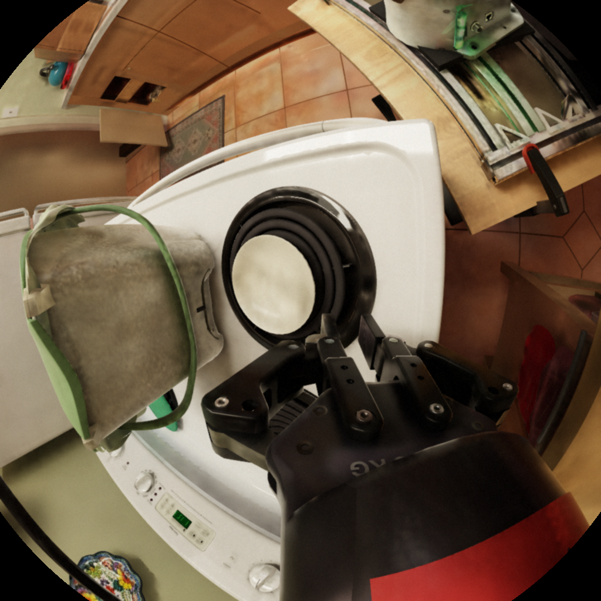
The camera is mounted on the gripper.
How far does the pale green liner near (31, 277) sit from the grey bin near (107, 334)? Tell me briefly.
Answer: Somewhere around 0.095 metres.
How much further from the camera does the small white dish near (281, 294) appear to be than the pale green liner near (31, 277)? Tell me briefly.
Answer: by 0.147 metres
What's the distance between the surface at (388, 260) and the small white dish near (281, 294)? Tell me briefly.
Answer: Looks like 0.112 metres.
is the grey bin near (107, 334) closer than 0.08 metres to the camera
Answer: No.
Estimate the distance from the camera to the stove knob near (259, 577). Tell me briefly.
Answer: Around 0.204 metres.
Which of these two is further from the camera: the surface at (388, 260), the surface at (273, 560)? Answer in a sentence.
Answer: That would be the surface at (273, 560).
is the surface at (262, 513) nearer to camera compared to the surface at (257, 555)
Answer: No.
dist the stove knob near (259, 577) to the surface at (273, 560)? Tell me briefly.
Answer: Around 0.043 metres.
